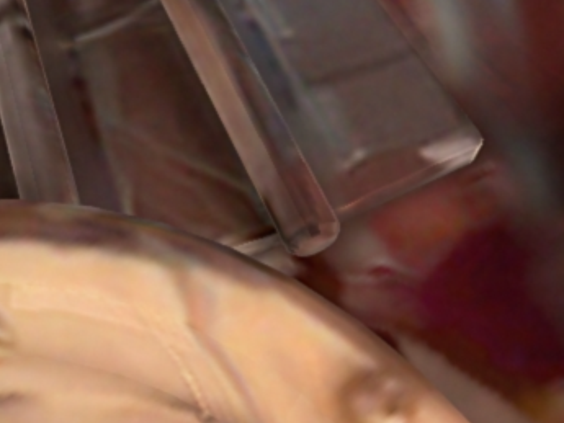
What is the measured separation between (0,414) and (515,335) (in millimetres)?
107

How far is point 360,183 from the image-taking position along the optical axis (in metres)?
0.21

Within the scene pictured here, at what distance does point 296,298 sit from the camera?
152 mm

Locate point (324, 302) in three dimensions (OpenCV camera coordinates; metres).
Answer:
(0.006, 0.014, 0.154)

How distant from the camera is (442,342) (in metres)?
0.21

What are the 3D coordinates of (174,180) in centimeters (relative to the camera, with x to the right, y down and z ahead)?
(-2.3, -0.6, 20.8)

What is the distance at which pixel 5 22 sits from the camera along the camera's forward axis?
0.21 meters

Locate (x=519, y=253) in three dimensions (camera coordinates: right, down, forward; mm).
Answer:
(50, 9, 219)

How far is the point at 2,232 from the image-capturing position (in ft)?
0.50

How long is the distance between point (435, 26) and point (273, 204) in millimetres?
77

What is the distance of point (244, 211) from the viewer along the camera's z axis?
20.7cm

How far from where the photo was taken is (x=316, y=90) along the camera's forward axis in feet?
0.73

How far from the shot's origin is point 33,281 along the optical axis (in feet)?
0.49

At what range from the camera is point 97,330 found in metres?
0.15

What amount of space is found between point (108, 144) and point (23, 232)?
0.06m

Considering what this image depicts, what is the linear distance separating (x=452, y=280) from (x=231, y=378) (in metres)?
0.08

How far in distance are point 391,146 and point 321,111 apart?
1.7 centimetres
